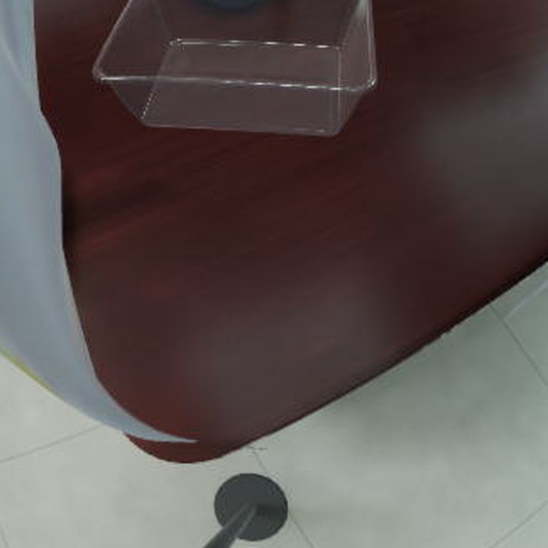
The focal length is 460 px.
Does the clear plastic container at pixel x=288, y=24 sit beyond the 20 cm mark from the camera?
yes

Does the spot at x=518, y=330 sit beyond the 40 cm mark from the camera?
yes

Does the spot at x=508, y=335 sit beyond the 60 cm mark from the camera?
yes

